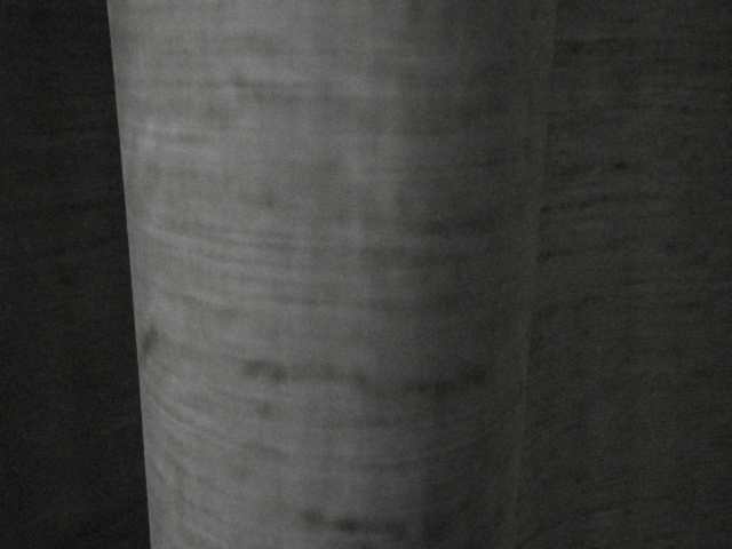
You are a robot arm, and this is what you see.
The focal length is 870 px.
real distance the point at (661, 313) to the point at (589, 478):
0.04 metres
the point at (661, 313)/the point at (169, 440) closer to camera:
The point at (169, 440)
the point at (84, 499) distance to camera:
0.16 metres
